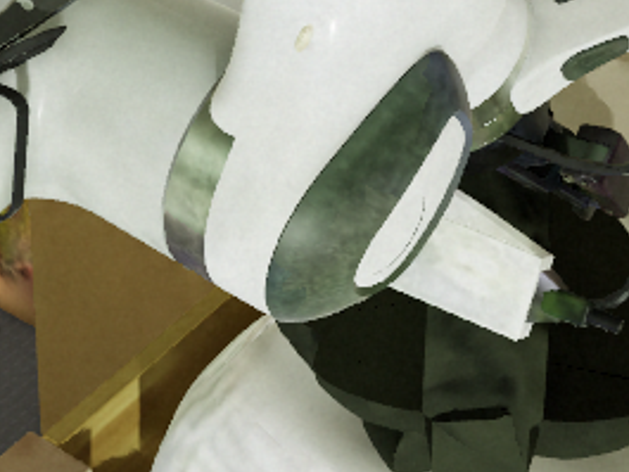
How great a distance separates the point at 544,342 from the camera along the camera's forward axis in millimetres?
659

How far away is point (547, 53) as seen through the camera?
1.760 feet

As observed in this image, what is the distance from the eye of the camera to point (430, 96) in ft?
1.47

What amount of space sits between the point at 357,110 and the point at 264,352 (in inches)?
17.31

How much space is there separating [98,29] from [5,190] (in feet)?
0.23

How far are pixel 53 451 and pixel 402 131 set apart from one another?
2.044 feet

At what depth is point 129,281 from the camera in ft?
6.78

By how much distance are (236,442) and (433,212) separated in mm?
393

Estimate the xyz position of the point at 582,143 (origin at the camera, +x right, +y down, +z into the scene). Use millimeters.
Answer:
(127, -44, 627)

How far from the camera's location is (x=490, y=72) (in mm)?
516

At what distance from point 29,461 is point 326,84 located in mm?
630

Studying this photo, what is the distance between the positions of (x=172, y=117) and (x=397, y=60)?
8.1cm

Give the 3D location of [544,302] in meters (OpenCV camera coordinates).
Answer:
(0.095, 0.027, 0.553)

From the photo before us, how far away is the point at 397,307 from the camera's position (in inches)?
29.82

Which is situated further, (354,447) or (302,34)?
(354,447)

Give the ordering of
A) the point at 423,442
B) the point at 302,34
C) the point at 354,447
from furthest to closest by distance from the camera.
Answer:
1. the point at 354,447
2. the point at 423,442
3. the point at 302,34

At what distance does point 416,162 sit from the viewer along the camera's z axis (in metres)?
0.45

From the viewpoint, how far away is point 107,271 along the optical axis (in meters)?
2.07

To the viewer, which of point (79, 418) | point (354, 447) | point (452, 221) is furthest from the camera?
point (79, 418)

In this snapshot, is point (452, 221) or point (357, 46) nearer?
point (357, 46)

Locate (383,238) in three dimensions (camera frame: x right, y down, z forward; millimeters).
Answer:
(24, 1, 462)

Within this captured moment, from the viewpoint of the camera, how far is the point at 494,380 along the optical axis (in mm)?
664

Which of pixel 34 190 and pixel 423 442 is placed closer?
pixel 34 190
